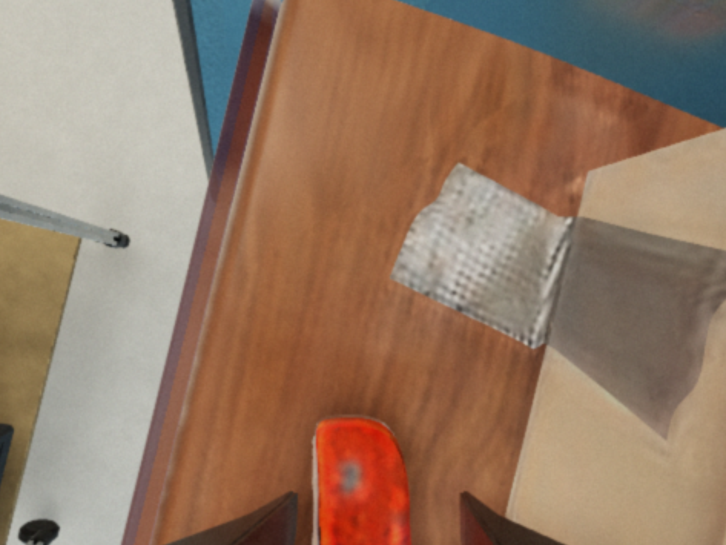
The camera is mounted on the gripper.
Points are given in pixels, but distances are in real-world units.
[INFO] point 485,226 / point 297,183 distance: 6.8 cm
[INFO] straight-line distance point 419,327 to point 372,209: 4.4 cm
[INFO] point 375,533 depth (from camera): 15.1 cm
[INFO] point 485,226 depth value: 19.0 cm
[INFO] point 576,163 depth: 19.7 cm
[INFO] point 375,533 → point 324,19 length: 16.3 cm
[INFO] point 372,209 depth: 18.3 cm
